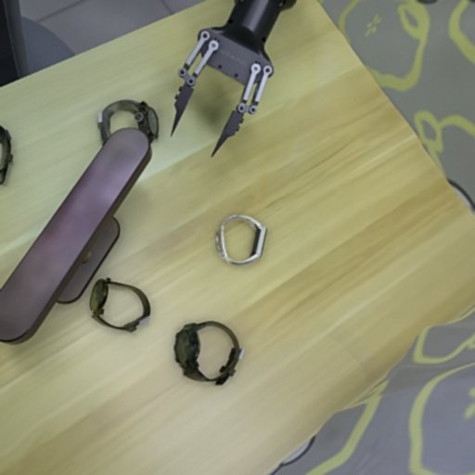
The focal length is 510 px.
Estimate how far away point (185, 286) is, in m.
0.659
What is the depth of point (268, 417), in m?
0.640
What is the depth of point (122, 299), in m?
0.637
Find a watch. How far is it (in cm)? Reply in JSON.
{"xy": [146, 121], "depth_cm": 66.1}
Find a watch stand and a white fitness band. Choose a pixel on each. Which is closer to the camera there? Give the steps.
Watch stand: pixel (64, 283), depth ~ 48.5 cm
White fitness band: pixel (257, 246), depth ~ 67.6 cm
Compare the depths: 48.5 < 67.6
Closer: watch stand
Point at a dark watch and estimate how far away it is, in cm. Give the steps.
Location: (101, 288)
Opposite edges: (91, 296), (149, 316)
Size in the image = sqrt((149 - 91)**2 + (316 - 296)**2) = 61 px
Real size ~ 7.4 cm
Depth = focal length * real size / size in the image = 510 * 7.4 / 61 = 61.9 cm
